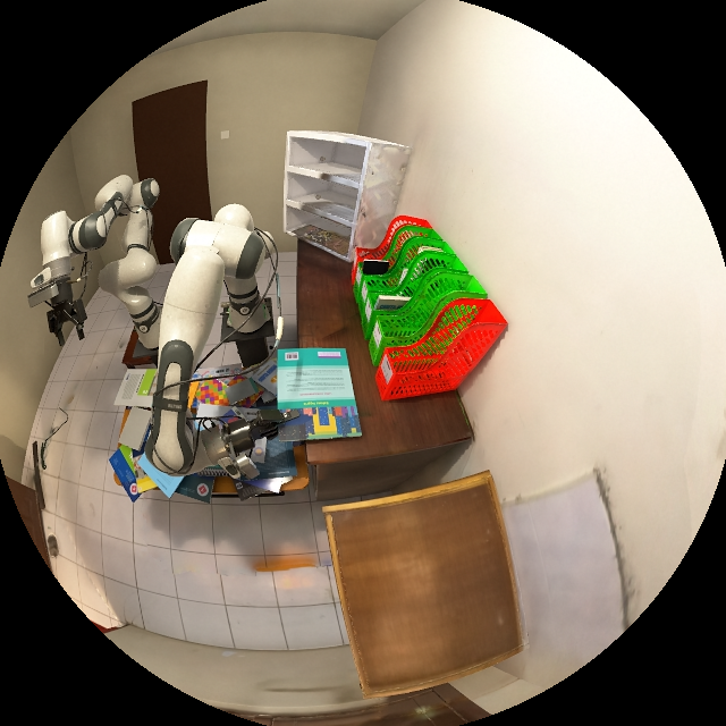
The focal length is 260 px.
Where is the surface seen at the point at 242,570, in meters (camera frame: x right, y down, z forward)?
(-0.631, 1.081, 0.939)

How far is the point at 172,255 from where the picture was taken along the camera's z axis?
0.39 metres

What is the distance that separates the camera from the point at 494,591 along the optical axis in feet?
1.29

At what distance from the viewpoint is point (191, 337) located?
0.37m

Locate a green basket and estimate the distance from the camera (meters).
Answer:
(361,277), 0.833 meters

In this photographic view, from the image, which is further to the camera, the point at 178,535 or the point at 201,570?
the point at 178,535

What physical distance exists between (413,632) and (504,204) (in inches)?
40.54

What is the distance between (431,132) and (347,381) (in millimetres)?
990

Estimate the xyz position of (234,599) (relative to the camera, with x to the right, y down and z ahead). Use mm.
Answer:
(-668, 1227, 818)

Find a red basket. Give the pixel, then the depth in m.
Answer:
[421, 222], 0.854 m

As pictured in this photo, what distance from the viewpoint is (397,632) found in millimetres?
352

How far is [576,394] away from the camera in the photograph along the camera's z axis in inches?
14.11

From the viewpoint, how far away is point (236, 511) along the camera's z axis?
1135 mm

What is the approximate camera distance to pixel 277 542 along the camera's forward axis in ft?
3.55

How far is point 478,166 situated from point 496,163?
80 millimetres

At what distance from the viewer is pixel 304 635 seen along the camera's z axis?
76.7 centimetres

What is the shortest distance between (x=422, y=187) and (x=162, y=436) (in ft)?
3.69

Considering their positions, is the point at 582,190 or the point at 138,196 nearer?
the point at 582,190

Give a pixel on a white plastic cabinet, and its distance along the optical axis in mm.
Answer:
[357, 209], 880 mm

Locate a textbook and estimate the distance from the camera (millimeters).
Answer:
(306, 383), 653 millimeters

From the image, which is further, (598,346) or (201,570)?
(201,570)
